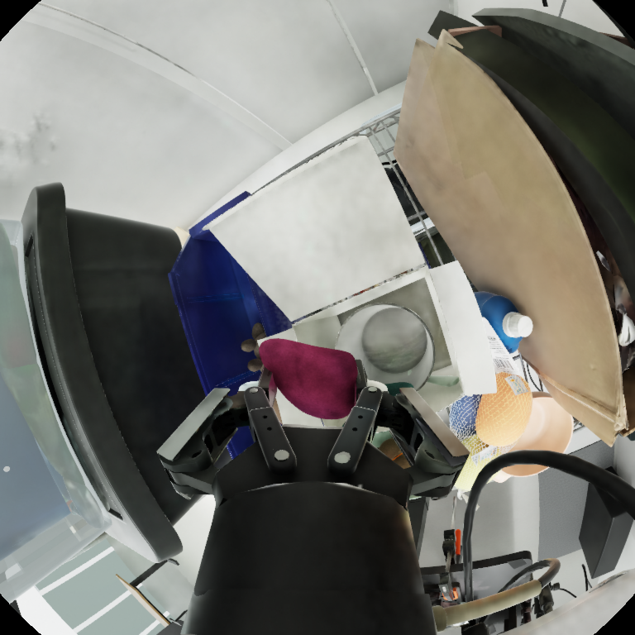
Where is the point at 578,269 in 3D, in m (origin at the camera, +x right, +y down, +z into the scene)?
(0.168, -0.031, 0.132)

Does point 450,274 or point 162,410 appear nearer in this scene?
point 450,274

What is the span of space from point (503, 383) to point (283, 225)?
259 mm

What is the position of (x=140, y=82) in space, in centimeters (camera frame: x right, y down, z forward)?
(-49.5, -65.7, 51.0)

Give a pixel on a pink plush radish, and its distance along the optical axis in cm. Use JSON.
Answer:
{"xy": [296, 372], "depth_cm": 17.2}

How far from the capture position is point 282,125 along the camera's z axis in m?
1.01

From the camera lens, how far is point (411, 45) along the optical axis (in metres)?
0.71

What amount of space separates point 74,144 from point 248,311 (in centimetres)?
83.7

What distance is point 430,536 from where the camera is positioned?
113.5cm

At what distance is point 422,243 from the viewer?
0.68 metres

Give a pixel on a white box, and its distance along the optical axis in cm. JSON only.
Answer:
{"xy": [326, 227], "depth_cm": 21.0}

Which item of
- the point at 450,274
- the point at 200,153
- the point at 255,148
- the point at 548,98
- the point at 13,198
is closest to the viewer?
the point at 548,98

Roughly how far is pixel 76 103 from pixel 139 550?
3.336 feet

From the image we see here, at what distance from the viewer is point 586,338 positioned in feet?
0.47

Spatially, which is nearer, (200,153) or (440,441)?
(440,441)

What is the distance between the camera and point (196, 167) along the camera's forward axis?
1.03 m

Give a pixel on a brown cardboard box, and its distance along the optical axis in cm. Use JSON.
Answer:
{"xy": [513, 224], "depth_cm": 18.3}

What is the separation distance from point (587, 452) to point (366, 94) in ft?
6.08

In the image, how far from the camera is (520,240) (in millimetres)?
184

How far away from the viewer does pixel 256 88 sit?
2.476 ft
